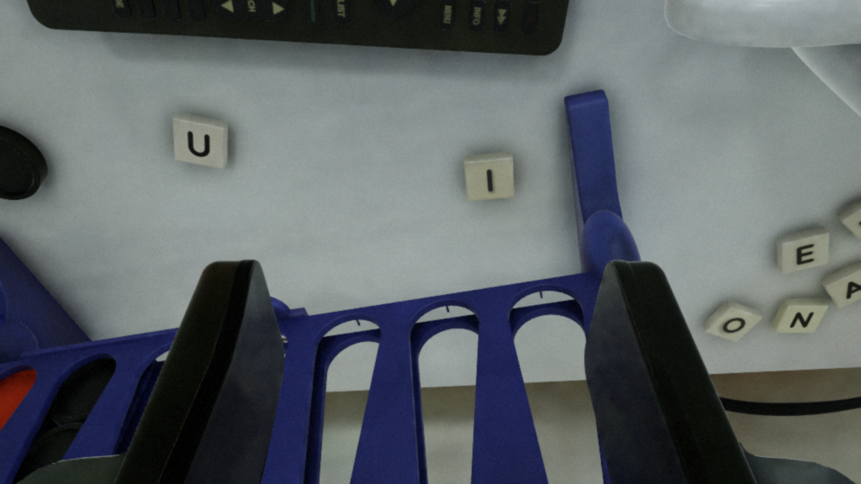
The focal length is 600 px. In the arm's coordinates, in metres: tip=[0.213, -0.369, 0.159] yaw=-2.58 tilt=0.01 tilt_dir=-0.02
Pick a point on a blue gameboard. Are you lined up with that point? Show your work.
Blue gameboard: at (496, 397)
Going straight down, the gripper lands at: (436, 12)
Error right in the image ≈ 0.019 m
Error up in the image ≈ -0.089 m
Image right, in the arm's axes = (cos(yaw), sin(yaw)) = (cos(-2.58), sin(-2.58)) = (-0.846, -0.533)
Image up, in the arm's axes = (-sin(yaw), cos(yaw)) = (0.533, -0.846)
Move = error right · image right + error up · image up = 0.019 · (-0.846, -0.533) + (-0.089) · (0.533, -0.846) = (-0.064, 0.065) m
Goal = tip + move = (0.213, -0.369) + (-0.064, 0.065) = (0.149, -0.304) m
Distance to move = √((-0.064)² + 0.065²) = 0.091 m
Lined up (within 0.02 m)? 0.091 ≥ 0.02, so no
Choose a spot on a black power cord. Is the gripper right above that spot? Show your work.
Black power cord: at (757, 411)
Going straight down, the gripper lands at: (436, 12)
Error right in the image ≈ 0.178 m
Error up in the image ≈ -0.223 m
Image right, in the arm's axes = (cos(yaw), sin(yaw)) = (cos(-2.58), sin(-2.58)) = (-0.846, -0.533)
Image up, in the arm's axes = (-sin(yaw), cos(yaw)) = (0.533, -0.846)
Move = error right · image right + error up · image up = 0.178 · (-0.846, -0.533) + (-0.223) · (0.533, -0.846) = (-0.269, 0.094) m
Goal = tip + move = (0.213, -0.369) + (-0.269, 0.094) = (-0.056, -0.275) m
Distance to move = √((-0.269)² + 0.094²) = 0.285 m
Lined up (within 0.02 m)? 0.285 ≥ 0.02, so no
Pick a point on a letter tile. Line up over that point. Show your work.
Letter tile: at (843, 280)
Going straight down, the gripper lands at: (436, 12)
Error right in the image ≈ 0.184 m
Error up in the image ≈ -0.125 m
Image right, in the arm's axes = (cos(yaw), sin(yaw)) = (cos(-2.58), sin(-2.58)) = (-0.846, -0.533)
Image up, in the arm's axes = (-sin(yaw), cos(yaw)) = (0.533, -0.846)
Move = error right · image right + error up · image up = 0.184 · (-0.846, -0.533) + (-0.125) · (0.533, -0.846) = (-0.222, 0.008) m
Goal = tip + move = (0.213, -0.369) + (-0.222, 0.008) = (-0.009, -0.361) m
Distance to move = √((-0.222)² + 0.008²) = 0.222 m
Already lined up (within 0.02 m)? 0.222 ≥ 0.02, so no
